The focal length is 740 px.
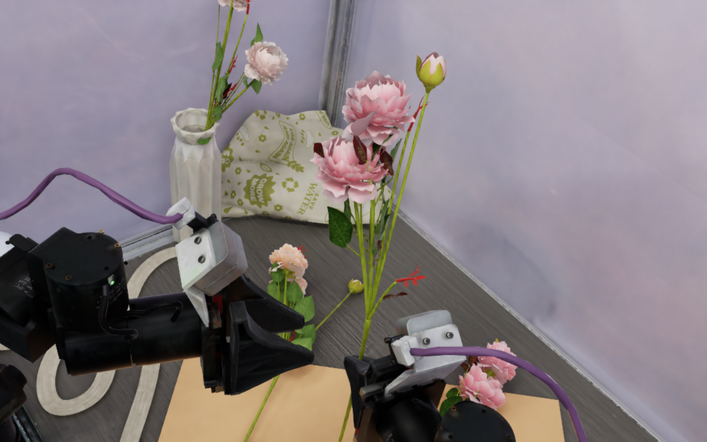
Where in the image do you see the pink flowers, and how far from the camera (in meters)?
(388, 101), 0.569 meters

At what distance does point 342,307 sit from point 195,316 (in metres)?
0.60

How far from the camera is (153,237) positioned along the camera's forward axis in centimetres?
127.3

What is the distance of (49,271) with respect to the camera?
0.54m

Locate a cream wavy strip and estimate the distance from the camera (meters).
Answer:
(43, 380), 1.020 meters

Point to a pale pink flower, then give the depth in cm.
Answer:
(259, 59), 98.5 cm

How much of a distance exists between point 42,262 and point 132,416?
1.672ft

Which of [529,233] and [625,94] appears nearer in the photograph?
[625,94]

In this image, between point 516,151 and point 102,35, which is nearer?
point 102,35

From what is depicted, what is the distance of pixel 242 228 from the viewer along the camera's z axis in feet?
4.25

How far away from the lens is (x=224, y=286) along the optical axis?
1.853 ft

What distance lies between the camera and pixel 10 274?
2.012ft

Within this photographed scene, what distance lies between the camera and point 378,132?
0.58 metres

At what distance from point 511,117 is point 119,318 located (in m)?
0.72

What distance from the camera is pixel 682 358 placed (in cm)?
103.9

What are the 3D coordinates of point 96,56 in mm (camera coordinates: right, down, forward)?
(-367, -234, 1056)

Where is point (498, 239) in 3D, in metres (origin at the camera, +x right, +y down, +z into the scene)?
(0.242, 0.031, 1.238)

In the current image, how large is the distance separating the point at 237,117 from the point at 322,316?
0.40m

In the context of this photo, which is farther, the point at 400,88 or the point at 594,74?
the point at 594,74

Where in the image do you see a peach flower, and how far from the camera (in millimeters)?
[291,275], 1135 millimeters

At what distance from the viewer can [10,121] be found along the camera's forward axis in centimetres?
102.8
